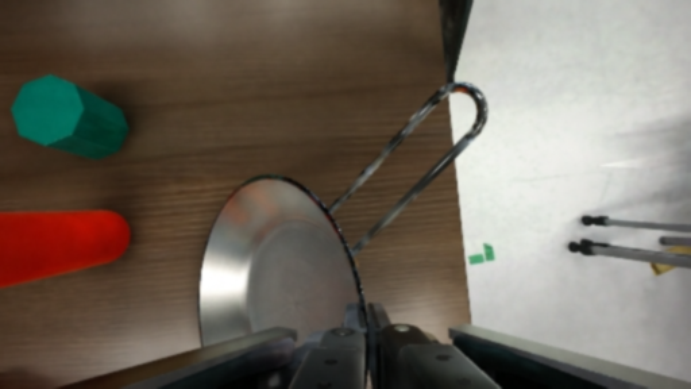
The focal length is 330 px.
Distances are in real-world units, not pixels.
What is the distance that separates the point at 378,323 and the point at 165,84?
0.215m

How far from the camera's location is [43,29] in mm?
226

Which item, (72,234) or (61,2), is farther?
(61,2)

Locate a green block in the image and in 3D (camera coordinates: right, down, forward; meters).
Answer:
(78, 110), at (-0.147, -0.047, 0.180)

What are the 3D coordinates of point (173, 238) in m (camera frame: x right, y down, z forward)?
(-0.113, 0.029, 0.214)

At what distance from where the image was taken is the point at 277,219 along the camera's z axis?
190mm

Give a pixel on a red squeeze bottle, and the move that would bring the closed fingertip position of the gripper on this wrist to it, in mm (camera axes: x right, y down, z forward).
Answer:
(66, 232), offset (-149, -36, 34)

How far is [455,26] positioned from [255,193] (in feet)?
0.550

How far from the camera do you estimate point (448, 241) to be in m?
0.218

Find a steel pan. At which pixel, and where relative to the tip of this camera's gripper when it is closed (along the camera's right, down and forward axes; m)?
(277,270), offset (-0.047, -0.011, 0.059)

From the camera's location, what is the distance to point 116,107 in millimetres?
215

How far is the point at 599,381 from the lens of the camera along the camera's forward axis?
0.061m

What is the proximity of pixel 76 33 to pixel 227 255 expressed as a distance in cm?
18.9

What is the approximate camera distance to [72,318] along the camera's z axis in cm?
20.8

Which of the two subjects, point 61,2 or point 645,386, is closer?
point 645,386

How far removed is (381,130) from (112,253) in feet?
0.613

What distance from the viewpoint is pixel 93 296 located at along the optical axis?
8.27 inches

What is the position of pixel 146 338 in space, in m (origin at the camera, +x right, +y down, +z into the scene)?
(-0.127, 0.092, 0.208)

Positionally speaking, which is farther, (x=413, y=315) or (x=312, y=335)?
(x=413, y=315)

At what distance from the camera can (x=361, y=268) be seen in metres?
0.215
